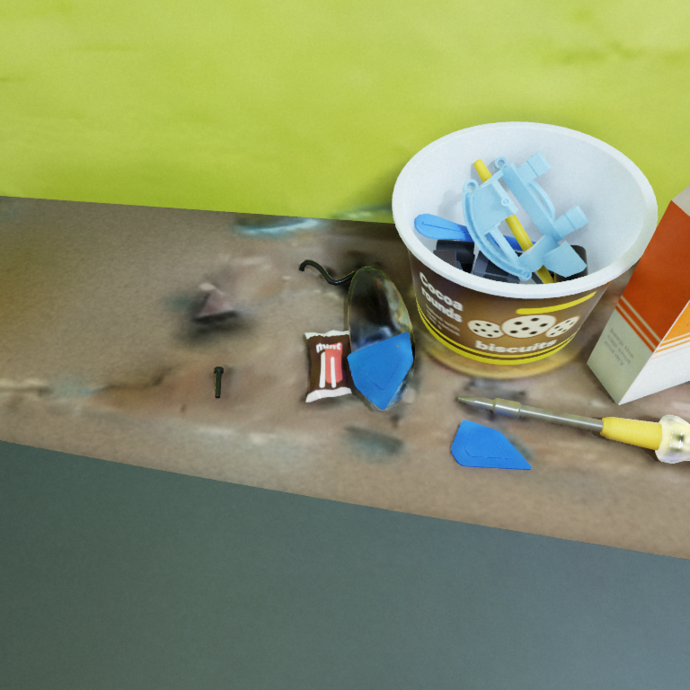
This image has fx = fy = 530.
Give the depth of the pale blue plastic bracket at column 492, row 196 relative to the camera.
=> I'd estimate 0.248 metres.
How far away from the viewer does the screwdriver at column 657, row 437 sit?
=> The screwdriver at column 657, row 437 sits about 0.222 metres away.
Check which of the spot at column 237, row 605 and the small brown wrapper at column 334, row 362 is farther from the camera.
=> The small brown wrapper at column 334, row 362 is more distant.
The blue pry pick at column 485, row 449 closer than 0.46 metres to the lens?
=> Yes.
